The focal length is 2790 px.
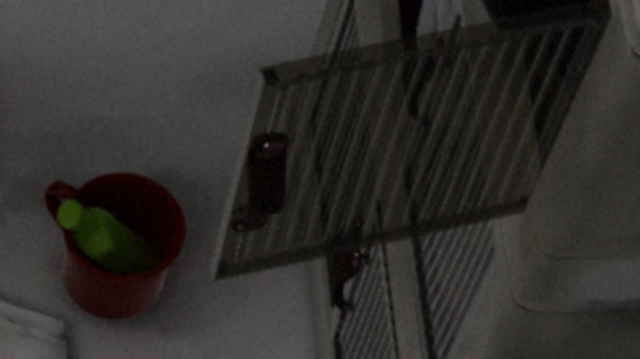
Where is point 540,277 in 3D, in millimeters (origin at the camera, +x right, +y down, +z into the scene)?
(124, 55, 1565)

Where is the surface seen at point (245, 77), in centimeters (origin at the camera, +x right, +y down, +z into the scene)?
(-6.1, -8.3, 228.4)

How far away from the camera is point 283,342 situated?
7.112ft

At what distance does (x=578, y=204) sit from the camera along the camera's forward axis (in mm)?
1493

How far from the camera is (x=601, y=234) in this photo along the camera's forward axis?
1524 mm

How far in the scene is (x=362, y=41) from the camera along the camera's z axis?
6.599 ft

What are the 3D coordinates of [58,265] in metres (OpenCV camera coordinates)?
(-0.202, 0.066, 2.169)

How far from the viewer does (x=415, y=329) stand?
1.839m

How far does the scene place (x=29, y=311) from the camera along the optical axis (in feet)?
6.925

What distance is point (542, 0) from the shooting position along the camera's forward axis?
59.23 inches

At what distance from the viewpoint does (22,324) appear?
6.906ft

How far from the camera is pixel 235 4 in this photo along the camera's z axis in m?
2.319
